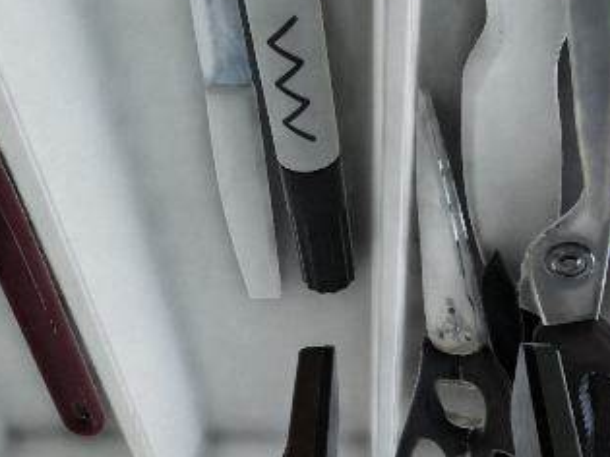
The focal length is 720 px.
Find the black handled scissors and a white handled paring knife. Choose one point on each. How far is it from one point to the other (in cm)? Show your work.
Black handled scissors: at (576, 258), depth ≈ 20.8 cm
White handled paring knife: at (215, 26), depth ≈ 20.1 cm
Gap in the image plane ≈ 12.1 cm
Depth gap = 20.8 - 20.1 = 0.7 cm
Distance = √(gap in the image plane² + depth gap²) = √(12.1² + 0.7²) = 12.1 cm
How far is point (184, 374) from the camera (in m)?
0.32
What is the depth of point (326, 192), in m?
0.23
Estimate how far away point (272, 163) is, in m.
0.24
